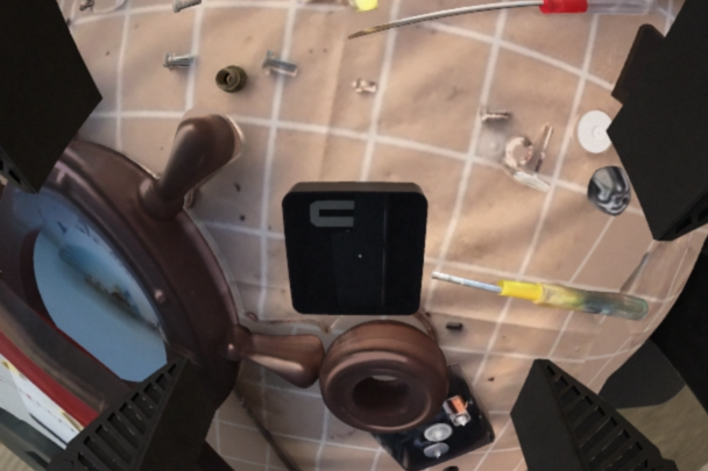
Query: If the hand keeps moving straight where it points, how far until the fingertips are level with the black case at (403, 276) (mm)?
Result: 53 millimeters
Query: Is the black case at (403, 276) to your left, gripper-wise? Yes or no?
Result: no
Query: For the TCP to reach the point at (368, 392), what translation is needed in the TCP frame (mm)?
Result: 2 millimeters right; 55 millimeters down; 23 millimeters forward
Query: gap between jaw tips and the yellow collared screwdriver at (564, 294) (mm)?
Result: 105 millimeters
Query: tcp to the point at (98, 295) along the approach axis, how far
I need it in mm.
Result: 41 millimeters
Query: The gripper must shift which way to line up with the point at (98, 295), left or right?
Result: left
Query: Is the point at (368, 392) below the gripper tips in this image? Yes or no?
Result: yes
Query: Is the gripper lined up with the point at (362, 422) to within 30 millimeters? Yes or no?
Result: no
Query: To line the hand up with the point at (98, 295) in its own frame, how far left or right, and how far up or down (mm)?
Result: 149 millimeters left; 15 millimeters down
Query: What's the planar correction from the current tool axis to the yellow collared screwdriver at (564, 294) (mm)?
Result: 96 millimeters right; 11 millimeters down
